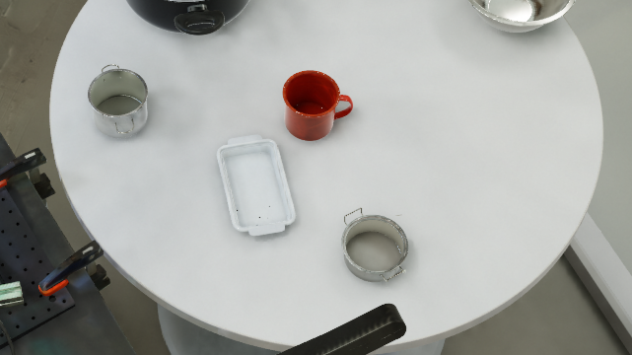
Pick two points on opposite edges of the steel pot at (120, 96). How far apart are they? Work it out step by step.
True size ≈ 9.2 cm
Opposite edges: (88, 101), (145, 101)
Size in pixels = 145 - 88 = 57 px
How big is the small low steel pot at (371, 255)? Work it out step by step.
True size ≈ 10.1 cm
Opposite edges: (374, 214), (374, 281)
Size in pixels = 281 - 214 = 67 px
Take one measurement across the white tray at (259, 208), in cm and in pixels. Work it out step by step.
True size ≈ 9.9 cm
Opposite edges: (224, 192), (285, 178)
Size in pixels = √((285 - 224)² + (192 - 178)²) = 63 px
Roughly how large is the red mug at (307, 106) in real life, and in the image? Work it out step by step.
True size ≈ 11.2 cm
Opposite edges: (286, 127), (334, 81)
Size in pixels = √((334 - 286)² + (127 - 81)²) = 66 px
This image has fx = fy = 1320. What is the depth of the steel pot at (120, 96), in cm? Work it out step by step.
Distance from the camera = focal length × true size / size in pixels = 1320 × 9.2 / 57 = 213.1 cm
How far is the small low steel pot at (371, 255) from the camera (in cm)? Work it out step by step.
Distance from the camera = focal length × true size / size in pixels = 1320 × 10.1 / 67 = 199.0 cm
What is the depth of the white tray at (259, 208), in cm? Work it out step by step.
Distance from the camera = focal length × true size / size in pixels = 1320 × 9.9 / 63 = 207.4 cm
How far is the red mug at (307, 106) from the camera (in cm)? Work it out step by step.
Distance from the camera = focal length × true size / size in pixels = 1320 × 11.2 / 66 = 224.0 cm
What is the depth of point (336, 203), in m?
2.057
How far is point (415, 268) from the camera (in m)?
1.980
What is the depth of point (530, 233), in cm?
201.3
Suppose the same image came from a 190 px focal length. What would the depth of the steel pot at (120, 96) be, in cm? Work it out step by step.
Distance from the camera = focal length × true size / size in pixels = 190 × 9.2 / 57 = 30.7 cm
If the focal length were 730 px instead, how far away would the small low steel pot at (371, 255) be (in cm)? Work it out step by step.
Distance from the camera = focal length × true size / size in pixels = 730 × 10.1 / 67 = 110.0 cm
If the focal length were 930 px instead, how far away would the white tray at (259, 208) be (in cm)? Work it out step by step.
Distance from the camera = focal length × true size / size in pixels = 930 × 9.9 / 63 = 146.1 cm
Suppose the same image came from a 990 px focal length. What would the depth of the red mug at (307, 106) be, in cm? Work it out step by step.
Distance from the camera = focal length × true size / size in pixels = 990 × 11.2 / 66 = 168.0 cm
